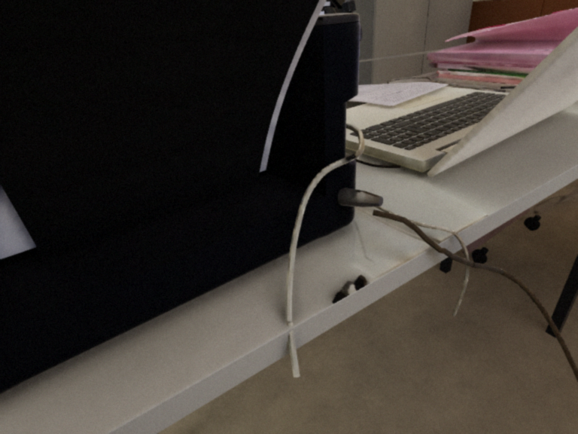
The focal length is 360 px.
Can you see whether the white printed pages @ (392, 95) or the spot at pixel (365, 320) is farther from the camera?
spot at pixel (365, 320)
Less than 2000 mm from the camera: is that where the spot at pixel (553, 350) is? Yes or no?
yes
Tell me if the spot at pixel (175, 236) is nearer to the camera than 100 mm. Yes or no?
no
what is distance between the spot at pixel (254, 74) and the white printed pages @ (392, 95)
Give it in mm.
541
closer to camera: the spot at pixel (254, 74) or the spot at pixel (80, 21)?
spot at pixel (80, 21)
